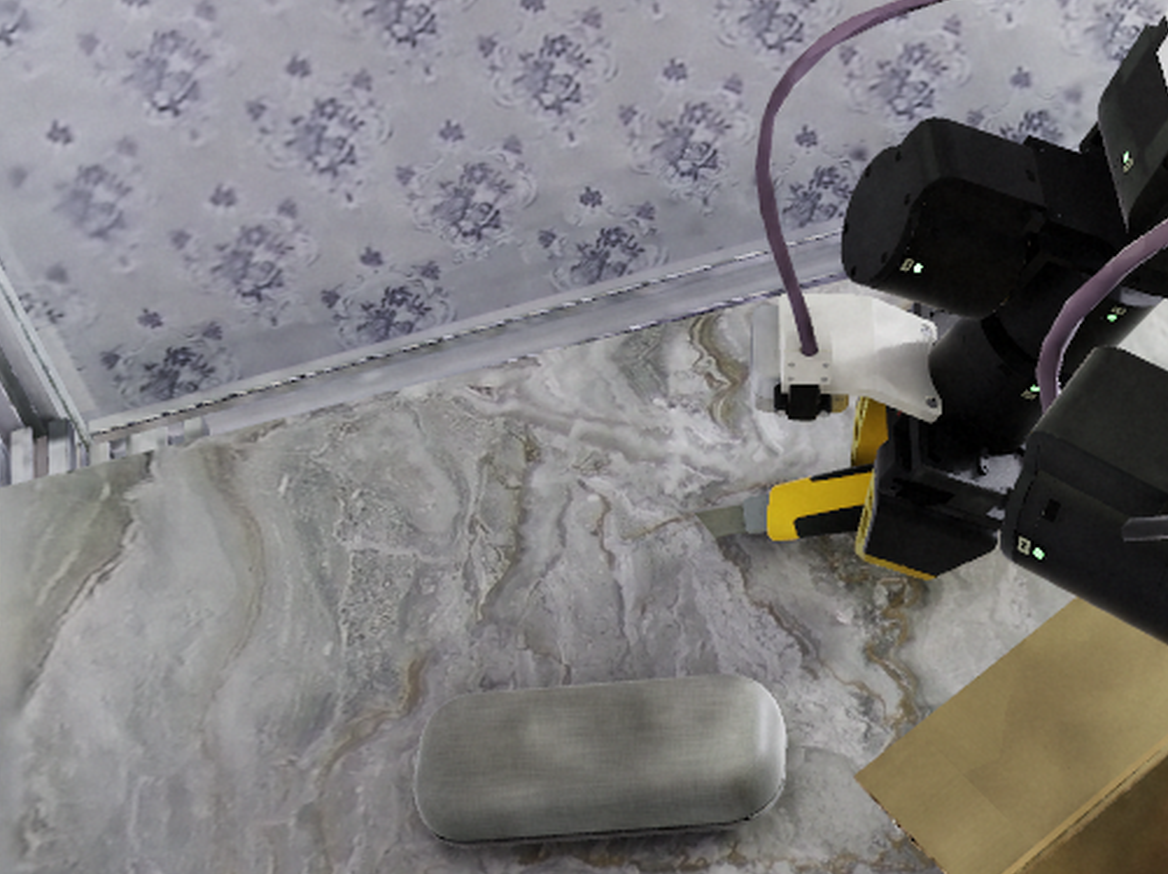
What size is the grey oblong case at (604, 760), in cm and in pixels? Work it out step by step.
Actual size ≈ 15.5 cm
Edge pixels: (415, 775), (785, 746)
Size in pixels = √((785 - 415)² + (775 - 746)²) = 371 px
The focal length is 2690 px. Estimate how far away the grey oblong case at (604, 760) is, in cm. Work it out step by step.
Distance = focal length · actual size / size in pixels = 2690 · 15.5 / 371 = 112.4 cm
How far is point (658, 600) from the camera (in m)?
1.22
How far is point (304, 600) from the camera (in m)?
1.25
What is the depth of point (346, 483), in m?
1.29
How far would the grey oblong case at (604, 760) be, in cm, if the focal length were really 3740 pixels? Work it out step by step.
Distance = focal length · actual size / size in pixels = 3740 · 15.5 / 371 = 156.3 cm
